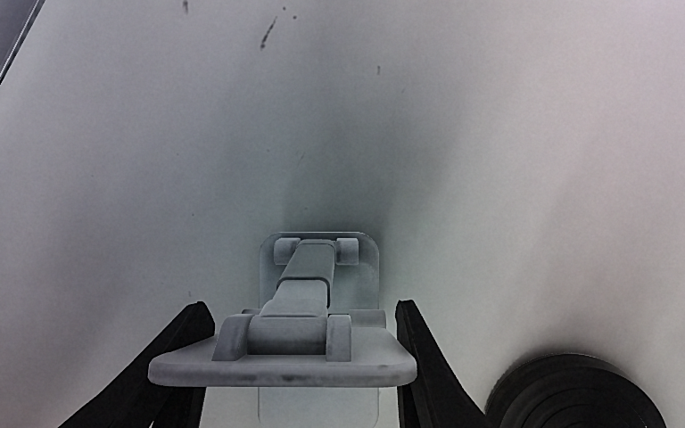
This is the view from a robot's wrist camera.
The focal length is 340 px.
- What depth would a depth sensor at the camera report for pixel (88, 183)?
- 24.0 centimetres
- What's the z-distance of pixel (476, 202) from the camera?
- 23.1 centimetres
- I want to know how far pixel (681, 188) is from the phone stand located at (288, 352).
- 28.5 centimetres
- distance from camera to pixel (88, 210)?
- 24.0 centimetres
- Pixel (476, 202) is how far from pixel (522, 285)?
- 6.4 centimetres
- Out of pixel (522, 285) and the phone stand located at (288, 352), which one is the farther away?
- Pixel (522, 285)
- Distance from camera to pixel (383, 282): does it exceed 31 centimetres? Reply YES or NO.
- NO
